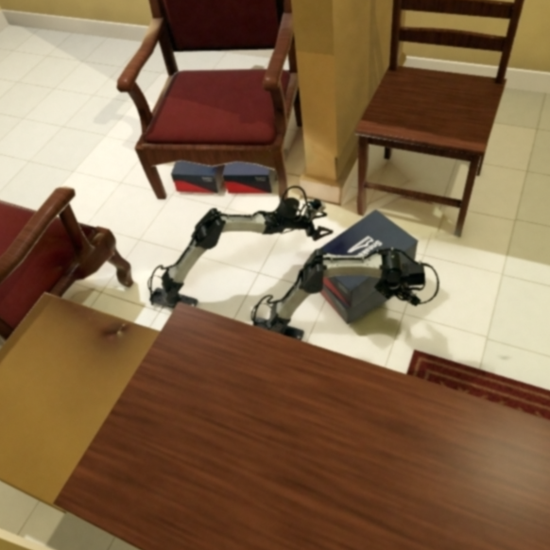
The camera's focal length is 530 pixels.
Camera distance of the dark wooden dining chair seen at 437,123? Tell me briefly.
That's 192 cm.
Depth reading at point 382,308? Tell me briefly.
Depth: 201 cm.
Camera-to-point 241,183 range? Tell me briefly.
Approximately 244 cm.
